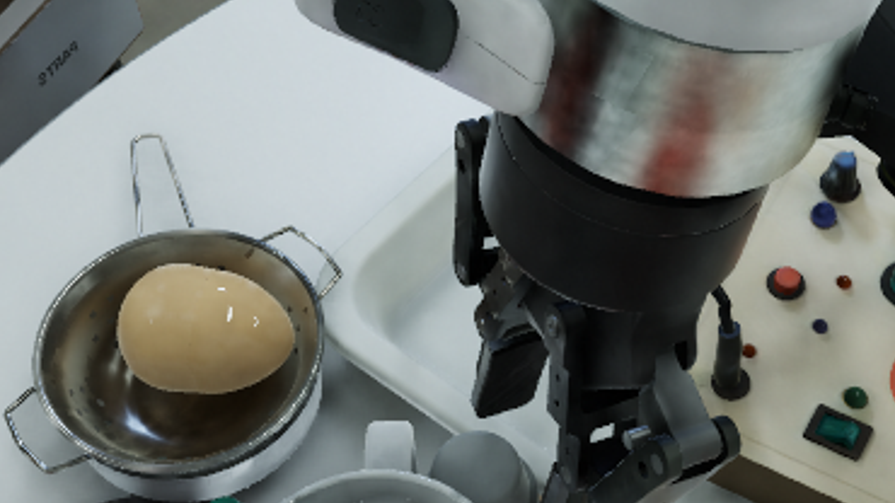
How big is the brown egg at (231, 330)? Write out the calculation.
True size ≈ 6.0 cm
Endpoints: (119, 323), (294, 335)
Apparent size = √((294 - 119)² + (335 - 323)²) = 175 px
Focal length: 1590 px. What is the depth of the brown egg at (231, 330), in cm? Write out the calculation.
Distance from the camera = focal length · true size / apparent size = 1590 · 6.0 / 175 = 54.5 cm
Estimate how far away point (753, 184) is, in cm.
37.6
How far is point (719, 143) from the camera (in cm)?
35.8
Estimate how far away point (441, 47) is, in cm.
36.4
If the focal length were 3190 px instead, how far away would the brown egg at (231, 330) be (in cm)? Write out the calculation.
Distance from the camera = focal length · true size / apparent size = 3190 · 6.0 / 175 = 109.4 cm
